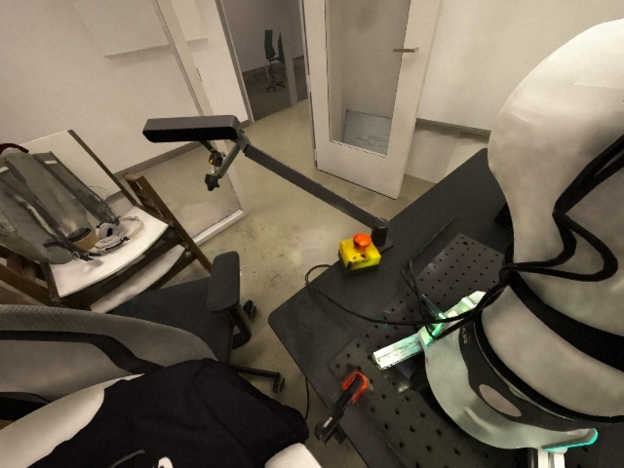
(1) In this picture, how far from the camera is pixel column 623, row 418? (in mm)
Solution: 167
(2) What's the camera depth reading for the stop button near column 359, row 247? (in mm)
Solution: 475
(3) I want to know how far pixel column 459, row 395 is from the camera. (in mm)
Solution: 273
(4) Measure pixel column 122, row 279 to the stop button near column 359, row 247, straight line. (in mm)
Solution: 1060
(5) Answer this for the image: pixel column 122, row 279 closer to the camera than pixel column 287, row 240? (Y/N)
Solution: Y.
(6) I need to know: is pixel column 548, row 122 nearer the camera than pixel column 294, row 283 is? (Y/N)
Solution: Y.
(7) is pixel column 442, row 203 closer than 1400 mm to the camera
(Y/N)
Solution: Y.
